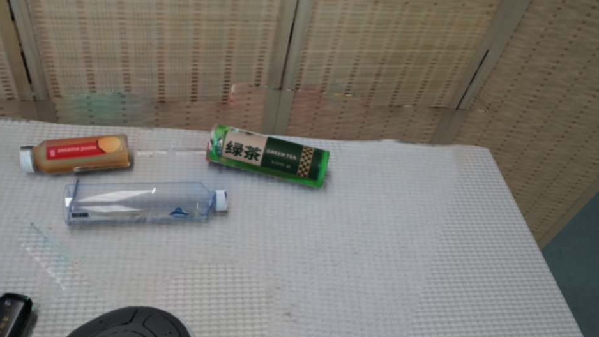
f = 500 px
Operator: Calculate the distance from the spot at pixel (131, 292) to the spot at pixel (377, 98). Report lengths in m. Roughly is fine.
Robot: 0.72
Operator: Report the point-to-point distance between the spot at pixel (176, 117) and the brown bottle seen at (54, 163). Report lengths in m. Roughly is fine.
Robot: 0.34
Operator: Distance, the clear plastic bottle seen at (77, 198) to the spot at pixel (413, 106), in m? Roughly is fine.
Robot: 0.81
